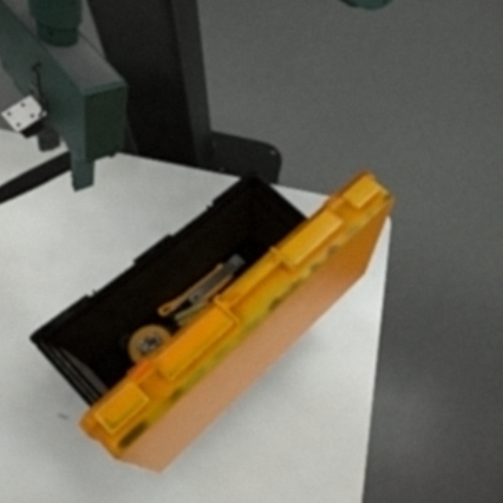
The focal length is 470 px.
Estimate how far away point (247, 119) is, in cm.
185.8
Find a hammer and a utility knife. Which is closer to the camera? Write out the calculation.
Hammer: at (22, 183), depth: about 58.2 cm
Utility knife: at (204, 286), depth: about 73.4 cm
Comparison: 58.2 < 73.4
Answer: hammer
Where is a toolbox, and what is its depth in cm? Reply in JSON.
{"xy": [87, 336], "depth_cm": 62.2}
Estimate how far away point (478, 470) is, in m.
1.43
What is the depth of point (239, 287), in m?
0.41
